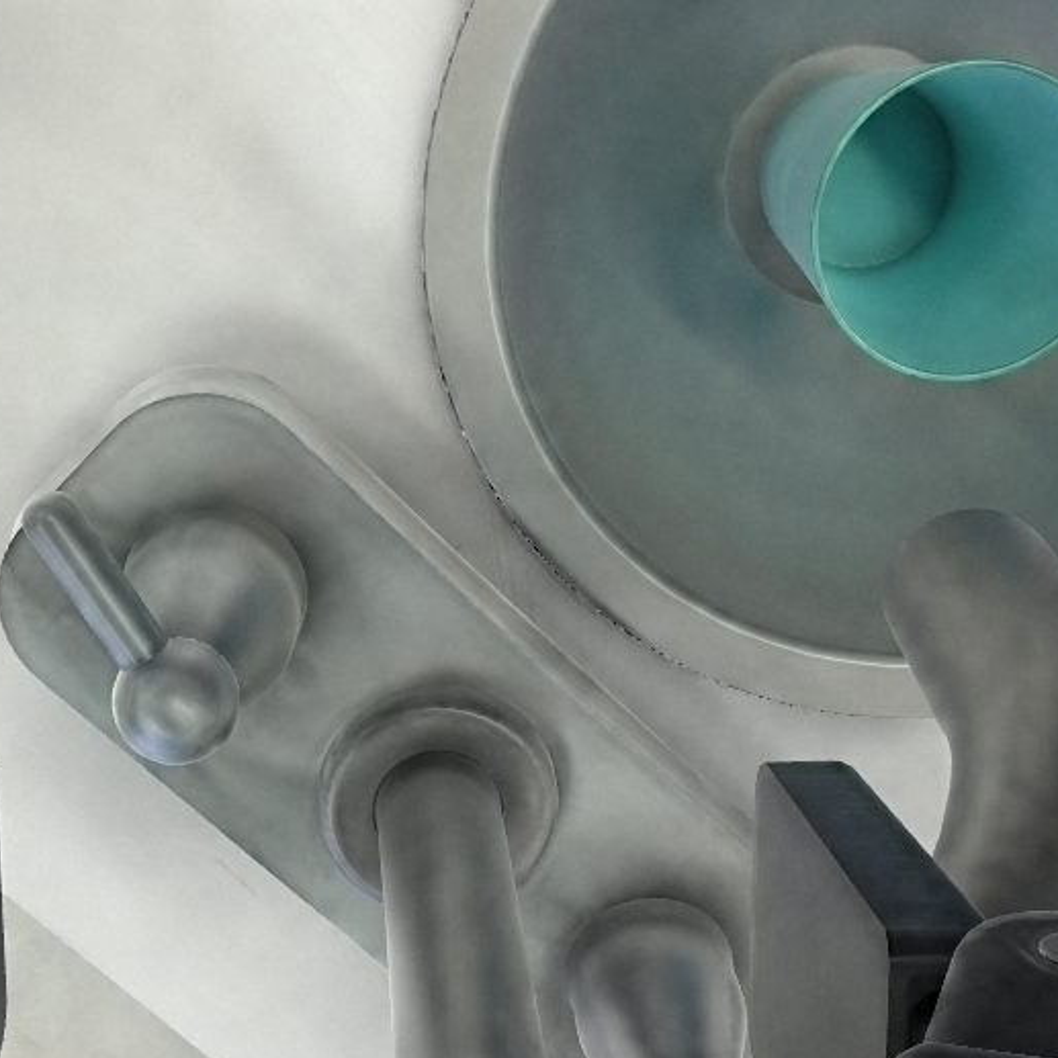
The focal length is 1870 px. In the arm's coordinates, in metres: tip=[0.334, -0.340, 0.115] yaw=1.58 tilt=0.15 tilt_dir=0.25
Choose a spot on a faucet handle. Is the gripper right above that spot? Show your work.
Faucet handle: pixel (209, 655)
Spot straight below the gripper: (361, 378)
Error right in the picture ≈ -0.021 m
Error up in the picture ≈ -0.024 m
Picture right, in the arm's axes = (cos(yaw), sin(yaw)) = (cos(1.58), sin(1.58)) = (-0.009, 1.000)
Picture up, in the arm's axes = (-sin(yaw), cos(yaw)) = (-1.000, -0.009)
Move = error right * picture right + error up * picture up = -0.021 * (-0.009, 1.000) + (-0.024) * (-1.000, -0.009) = (0.024, -0.021) m
Goal = tip + move = (0.334, -0.340) + (0.024, -0.021) = (0.358, -0.361) m
Length of the move = sqrt(0.024^2 + (-0.021)^2) = 0.032 m
Lined up (within 0.02 m)? 0.032 >= 0.02, so no
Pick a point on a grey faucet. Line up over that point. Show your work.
Grey faucet: pixel (1050, 670)
Spot straight below the gripper: (361, 378)
Error right in the picture ≈ 0.064 m
Error up in the picture ≈ 0.000 m
Picture right, in the arm's axes = (cos(yaw), sin(yaw)) = (cos(1.58), sin(1.58)) = (-0.009, 1.000)
Picture up, in the arm's axes = (-sin(yaw), cos(yaw)) = (-1.000, -0.009)
Move = error right * picture right + error up * picture up = 0.064 * (-0.009, 1.000) + 0.000 * (-1.000, -0.009) = (-0.001, 0.064) m
Goal = tip + move = (0.334, -0.340) + (-0.001, 0.064) = (0.333, -0.276) m
Length of the move = sqrt((-0.001)^2 + 0.064^2) = 0.064 m
Lined up before the move (within 0.02 m)? 0.064 >= 0.02, so no
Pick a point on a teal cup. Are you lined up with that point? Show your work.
Teal cup: pixel (874, 170)
Spot straight below the gripper: (361, 378)
Error right in the picture ≈ 0.095 m
Error up in the picture ≈ 0.025 m
Picture right, in the arm's axes = (cos(yaw), sin(yaw)) = (cos(1.58), sin(1.58)) = (-0.009, 1.000)
Picture up, in the arm's axes = (-sin(yaw), cos(yaw)) = (-1.000, -0.009)
Move = error right * picture right + error up * picture up = 0.095 * (-0.009, 1.000) + 0.025 * (-1.000, -0.009) = (-0.026, 0.095) m
Goal = tip + move = (0.334, -0.340) + (-0.026, 0.095) = (0.308, -0.245) m
Length of the move = sqrt((-0.026)^2 + 0.095^2) = 0.098 m
Lined up (within 0.02 m)? 0.098 >= 0.02, so no
